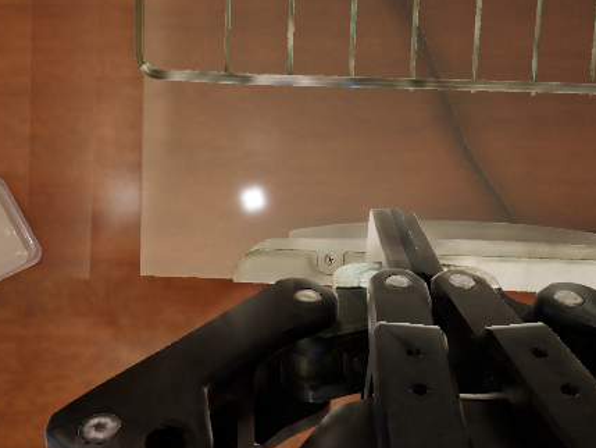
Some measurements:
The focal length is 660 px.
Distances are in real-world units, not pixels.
The direct distance between point (121, 386) and point (571, 408) works out to 6 cm.
Along the depth axis, point (343, 287) lies beyond point (571, 408) by 5 cm.
Point (121, 386) appears at a camera distance of 10 cm.
